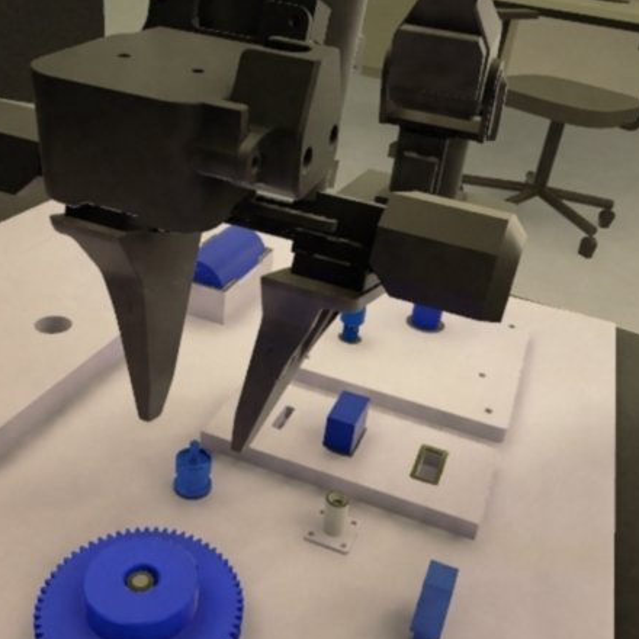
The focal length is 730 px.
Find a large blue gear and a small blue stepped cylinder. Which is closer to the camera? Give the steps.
Large blue gear: at (84, 599), depth ≈ 21.0 cm
Small blue stepped cylinder: at (189, 468), depth ≈ 27.0 cm
Compare the depths: 21.0 < 27.0
Closer: large blue gear
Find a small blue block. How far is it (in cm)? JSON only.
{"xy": [442, 581], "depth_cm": 22.2}
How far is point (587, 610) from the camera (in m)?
0.25
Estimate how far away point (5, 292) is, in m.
0.37
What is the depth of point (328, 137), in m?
0.18
